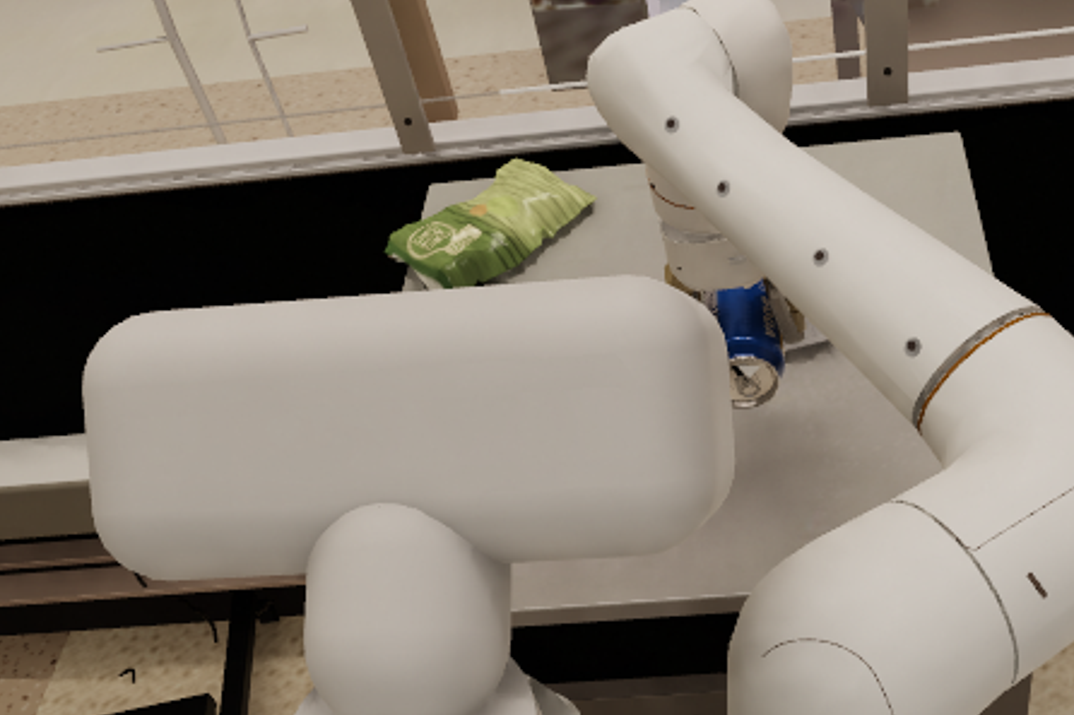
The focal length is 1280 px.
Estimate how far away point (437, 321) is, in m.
0.437
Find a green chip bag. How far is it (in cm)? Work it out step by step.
Pixel: (545, 203)
Endpoints: (416, 273), (563, 183)
Apparent size = √((563 − 416)² + (273 − 183)²) = 172 px
Physical size ≈ 18.4 cm
Depth = focal length × physical size ÷ apparent size = 1280 × 18.4 ÷ 172 = 136.9 cm
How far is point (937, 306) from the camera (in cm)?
64.4
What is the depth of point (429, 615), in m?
0.426
